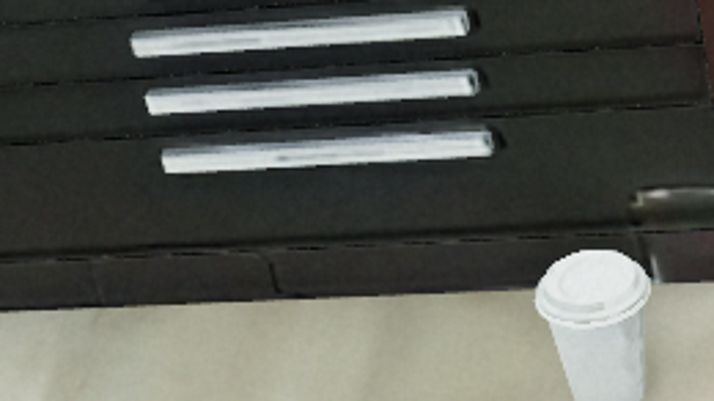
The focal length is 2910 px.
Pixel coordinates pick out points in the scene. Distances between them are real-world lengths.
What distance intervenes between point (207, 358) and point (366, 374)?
135 millimetres

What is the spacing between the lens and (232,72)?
7.127 feet

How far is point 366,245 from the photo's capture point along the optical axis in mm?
2239

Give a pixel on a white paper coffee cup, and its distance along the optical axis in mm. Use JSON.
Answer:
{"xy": [616, 347], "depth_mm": 2045}

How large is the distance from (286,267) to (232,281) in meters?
0.048

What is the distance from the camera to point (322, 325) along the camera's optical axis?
2243mm

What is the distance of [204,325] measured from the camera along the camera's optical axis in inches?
89.52

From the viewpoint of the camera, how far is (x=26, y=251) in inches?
90.68

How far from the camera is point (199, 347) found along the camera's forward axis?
2.250m

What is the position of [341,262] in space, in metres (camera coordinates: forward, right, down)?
(2.250, -0.012, 0.048)

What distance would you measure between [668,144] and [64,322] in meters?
0.516

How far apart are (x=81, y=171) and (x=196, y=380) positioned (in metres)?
0.186

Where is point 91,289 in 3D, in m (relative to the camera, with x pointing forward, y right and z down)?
(2.313, -0.210, 0.071)

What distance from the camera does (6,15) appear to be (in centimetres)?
217.9

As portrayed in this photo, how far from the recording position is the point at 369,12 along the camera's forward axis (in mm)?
2117
